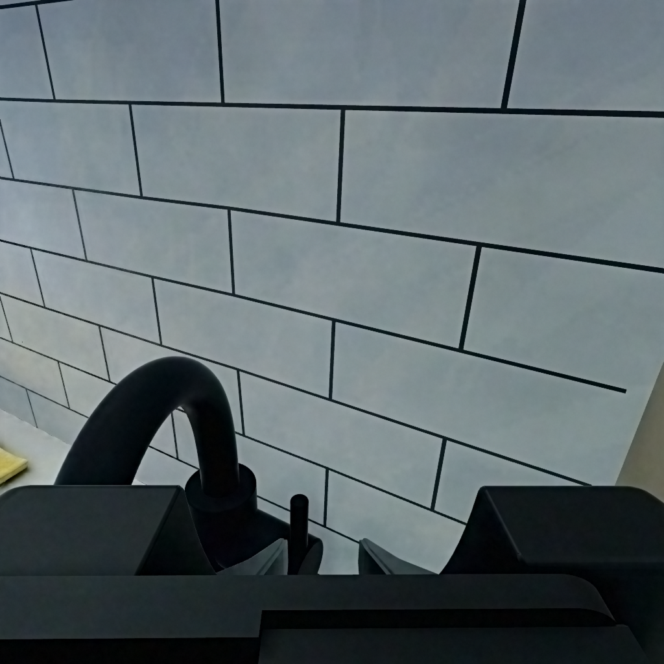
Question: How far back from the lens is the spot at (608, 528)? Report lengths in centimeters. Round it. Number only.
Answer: 4

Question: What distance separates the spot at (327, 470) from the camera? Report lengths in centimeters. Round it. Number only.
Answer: 21

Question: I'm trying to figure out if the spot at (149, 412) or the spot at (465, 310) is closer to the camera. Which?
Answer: spot at (149, 412)

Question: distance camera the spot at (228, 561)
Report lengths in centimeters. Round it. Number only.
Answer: 20

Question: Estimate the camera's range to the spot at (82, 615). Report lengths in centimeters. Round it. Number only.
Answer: 3

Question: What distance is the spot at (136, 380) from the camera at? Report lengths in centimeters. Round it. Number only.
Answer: 12

